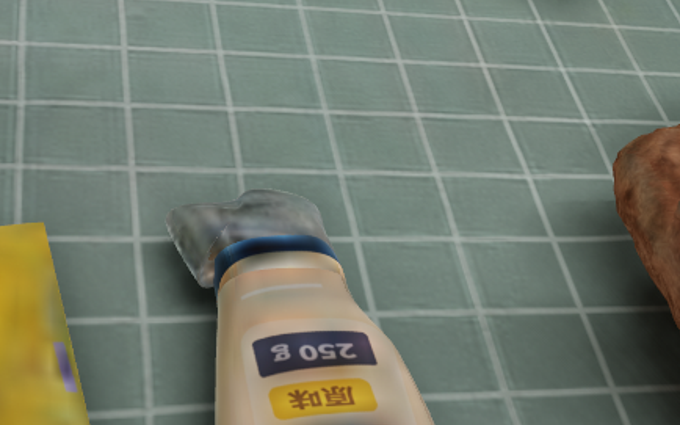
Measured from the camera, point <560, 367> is 42.8 centimeters away.
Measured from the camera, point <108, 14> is 49.8 centimeters away.
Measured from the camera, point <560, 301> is 45.1 centimeters away.
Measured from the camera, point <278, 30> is 52.2 centimeters away.
